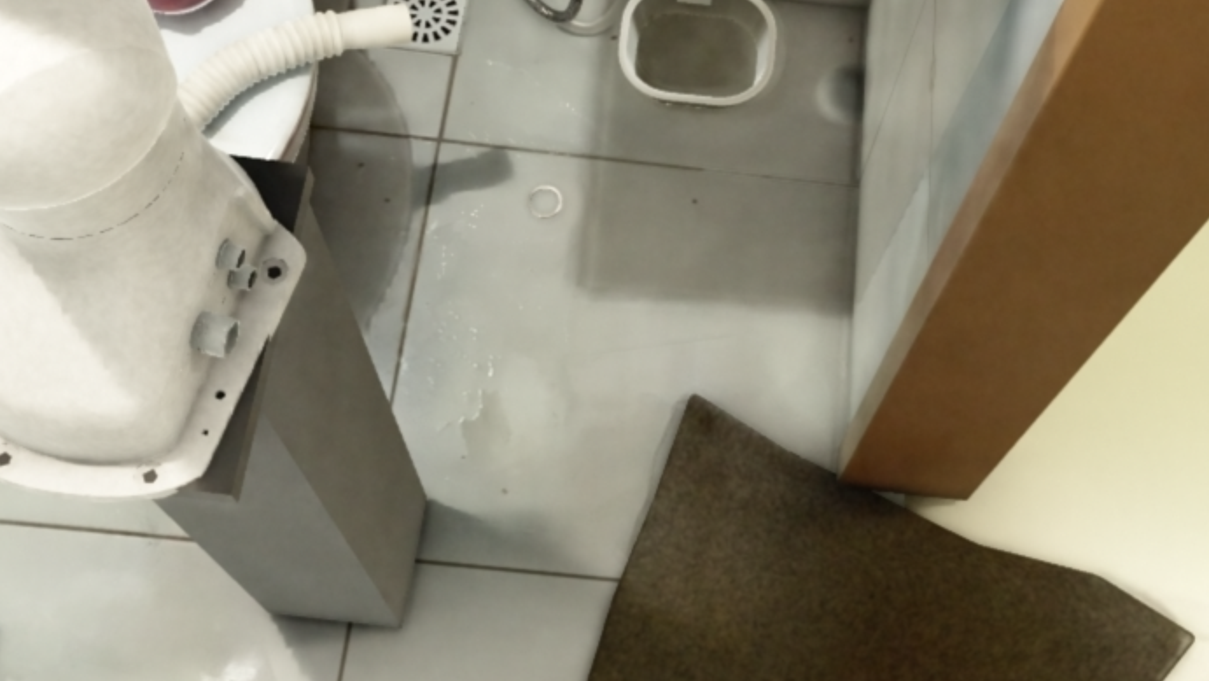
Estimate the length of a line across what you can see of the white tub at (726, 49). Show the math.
Actual size ~ 18.7 cm
Opposite edges: (620, 36), (774, 52)
Apparent size = sqrt((774 - 620)**2 + (52 - 36)**2) = 155 px
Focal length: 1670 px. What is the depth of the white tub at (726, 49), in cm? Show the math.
Distance = focal length * actual size / apparent size = 1670 * 18.7 / 155 = 201.5 cm
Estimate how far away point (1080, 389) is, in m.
1.93
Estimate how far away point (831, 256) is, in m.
1.97
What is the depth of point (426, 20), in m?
2.05
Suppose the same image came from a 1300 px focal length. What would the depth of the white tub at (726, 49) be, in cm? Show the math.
Distance = focal length * actual size / apparent size = 1300 * 18.7 / 155 = 156.8 cm
